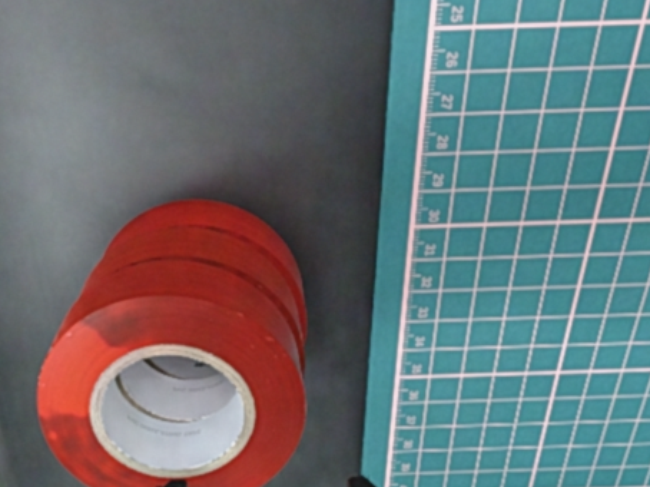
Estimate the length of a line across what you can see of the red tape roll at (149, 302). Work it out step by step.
Real size ≈ 5.8 cm
Edges: (39, 385), (303, 385)
Size in pixels = 303 − 39 = 264 px
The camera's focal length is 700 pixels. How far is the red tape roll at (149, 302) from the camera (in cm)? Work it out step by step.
Distance = focal length × real size / size in pixels = 700 × 5.8 / 264 = 15.4 cm
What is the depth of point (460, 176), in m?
0.184
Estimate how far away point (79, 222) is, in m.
0.192
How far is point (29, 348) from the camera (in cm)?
21.3
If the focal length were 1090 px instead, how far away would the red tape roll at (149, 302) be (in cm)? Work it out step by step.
Distance = focal length × real size / size in pixels = 1090 × 5.8 / 264 = 23.9 cm
